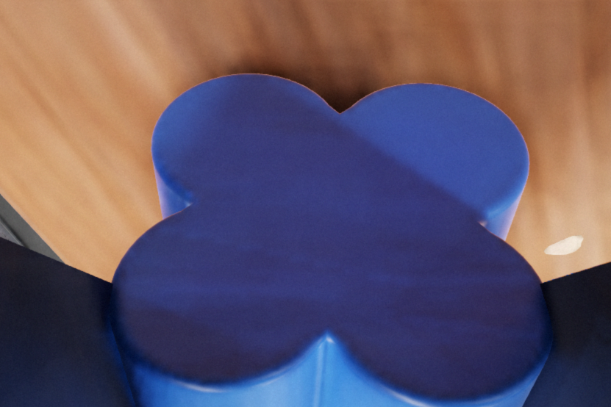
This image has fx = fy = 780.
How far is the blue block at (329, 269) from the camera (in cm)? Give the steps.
Real size ≈ 3.5 cm
Opposite edges: (115, 269), (534, 269)
Size in pixels = 534 - 115 = 419 px
Distance from the camera = focal length * real size / size in pixels = 780 * 3.5 / 419 = 6.5 cm
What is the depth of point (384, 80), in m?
0.090
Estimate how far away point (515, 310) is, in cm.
6.2
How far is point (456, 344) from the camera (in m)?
0.060
